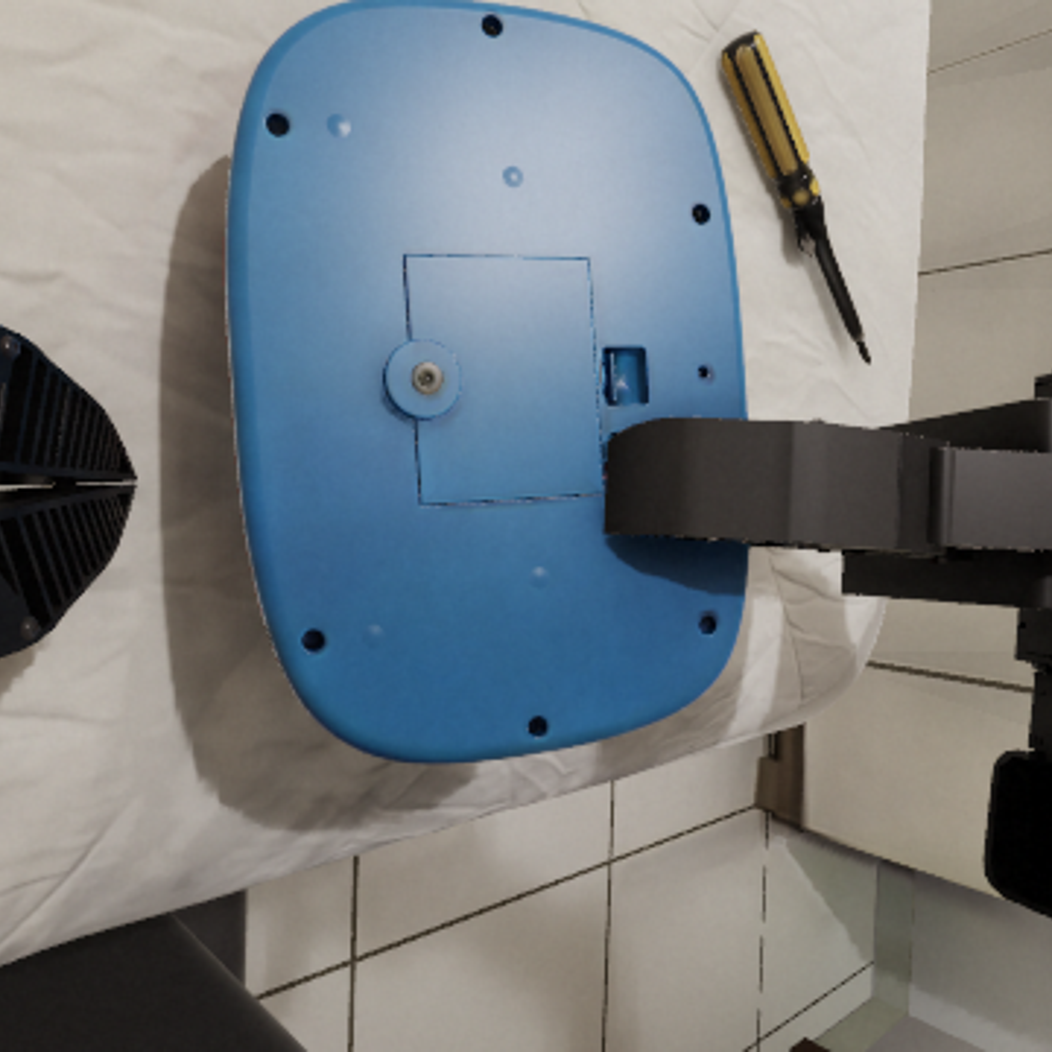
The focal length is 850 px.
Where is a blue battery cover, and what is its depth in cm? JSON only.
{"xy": [536, 395], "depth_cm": 19.8}
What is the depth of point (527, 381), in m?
0.20
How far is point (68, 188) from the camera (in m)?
0.20
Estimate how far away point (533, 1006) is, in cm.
125.0
